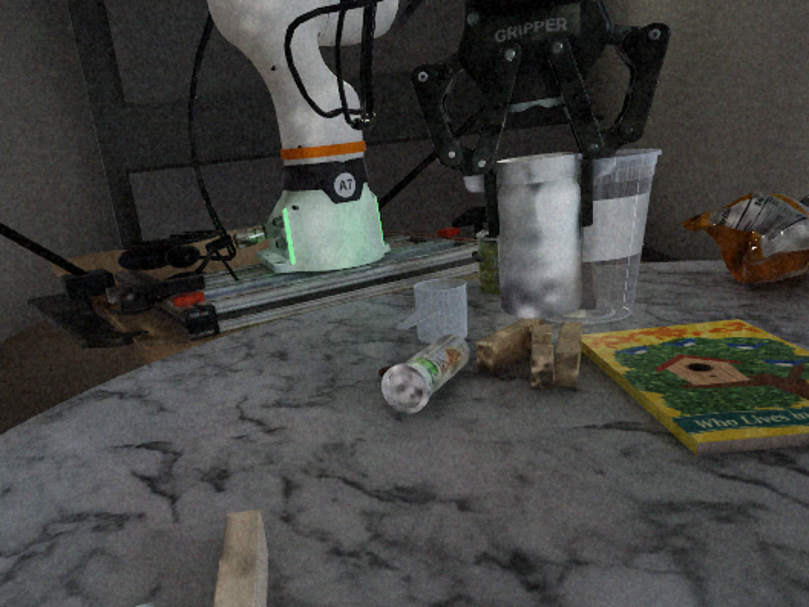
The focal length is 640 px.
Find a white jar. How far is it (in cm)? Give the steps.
Location: (527, 216)
Opposite edges: (538, 182), (540, 318)
Size in pixels = sqrt((540 - 538)^2 + (318 - 182)^2) = 136 px
True size: about 8.1 cm
Depth = focal length * true size / size in pixels = 640 * 8.1 / 136 = 38.1 cm
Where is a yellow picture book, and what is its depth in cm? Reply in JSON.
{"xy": [731, 371], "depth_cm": 41.4}
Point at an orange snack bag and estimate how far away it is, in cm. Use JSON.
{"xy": [748, 236], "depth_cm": 63.0}
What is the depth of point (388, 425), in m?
0.414
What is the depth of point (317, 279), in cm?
83.8
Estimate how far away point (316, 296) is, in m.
0.842
